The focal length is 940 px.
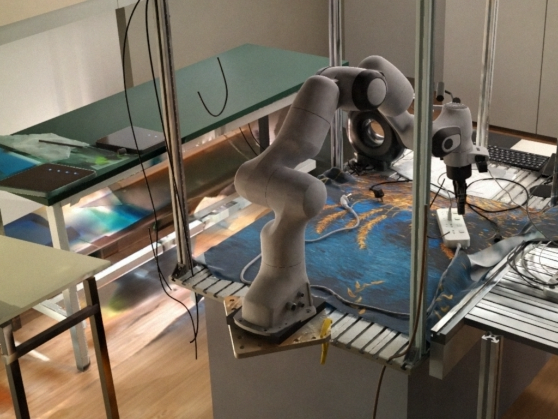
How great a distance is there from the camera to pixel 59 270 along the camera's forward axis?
2.948 meters

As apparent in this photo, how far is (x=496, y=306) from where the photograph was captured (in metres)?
2.359

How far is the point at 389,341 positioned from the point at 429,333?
10.2 centimetres

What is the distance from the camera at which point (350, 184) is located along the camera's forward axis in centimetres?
319.0

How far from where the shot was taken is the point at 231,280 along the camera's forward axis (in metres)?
2.664

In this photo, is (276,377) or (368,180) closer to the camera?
(276,377)

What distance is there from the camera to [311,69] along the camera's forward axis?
4356 mm

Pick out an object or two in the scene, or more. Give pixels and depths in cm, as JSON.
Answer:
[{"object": "flat rectangular slab", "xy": [49, 174], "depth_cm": 334.3}, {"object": "white paper sheets", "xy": [480, 189], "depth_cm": 311.3}, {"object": "light grey power cable", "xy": [355, 304], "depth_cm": 250.9}]

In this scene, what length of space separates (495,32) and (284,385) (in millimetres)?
1337

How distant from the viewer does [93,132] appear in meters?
3.750

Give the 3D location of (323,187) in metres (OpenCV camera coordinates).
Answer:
(0.107, -0.052, 2.258)

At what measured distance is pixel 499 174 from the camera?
320.6 centimetres

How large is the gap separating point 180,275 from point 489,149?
1325 mm

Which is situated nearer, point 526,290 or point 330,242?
point 526,290

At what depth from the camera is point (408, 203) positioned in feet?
10.012

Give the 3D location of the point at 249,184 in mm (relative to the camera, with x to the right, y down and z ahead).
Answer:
(-72, -62, 2312)

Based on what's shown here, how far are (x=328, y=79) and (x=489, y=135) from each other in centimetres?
141.0

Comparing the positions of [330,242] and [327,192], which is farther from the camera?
[327,192]
